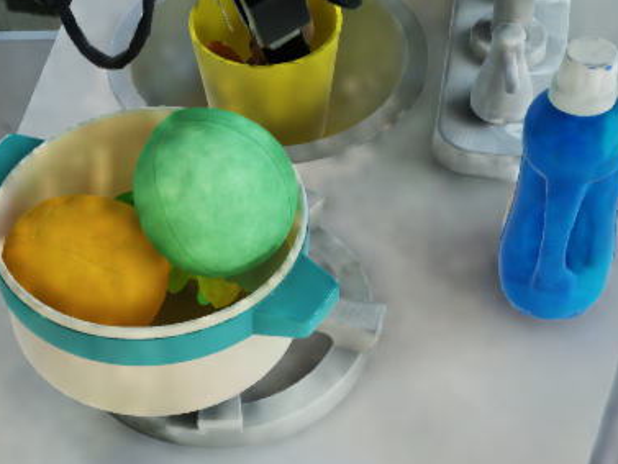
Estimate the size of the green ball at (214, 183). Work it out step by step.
True size ≈ 6.4 cm
Endpoints: (214, 108), (214, 277)
Size in pixels = 277 − 108 = 169 px
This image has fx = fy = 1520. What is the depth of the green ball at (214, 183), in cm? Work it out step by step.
Depth = focal length × true size / size in pixels = 1520 × 6.4 / 169 = 57.6 cm
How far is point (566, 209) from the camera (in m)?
0.590
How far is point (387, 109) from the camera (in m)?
0.748
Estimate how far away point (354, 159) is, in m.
0.728
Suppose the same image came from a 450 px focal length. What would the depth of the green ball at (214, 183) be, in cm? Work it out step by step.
Depth = focal length × true size / size in pixels = 450 × 6.4 / 169 = 17.0 cm
